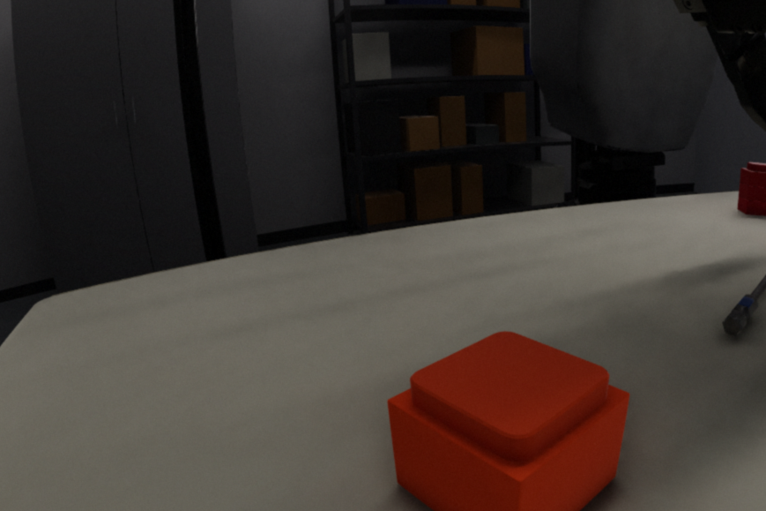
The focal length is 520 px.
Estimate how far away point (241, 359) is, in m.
0.15
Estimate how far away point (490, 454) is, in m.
0.08
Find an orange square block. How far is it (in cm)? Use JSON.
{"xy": [479, 442], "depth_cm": 7.9}
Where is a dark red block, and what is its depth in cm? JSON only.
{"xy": [753, 193], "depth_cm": 28.6}
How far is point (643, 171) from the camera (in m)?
0.49
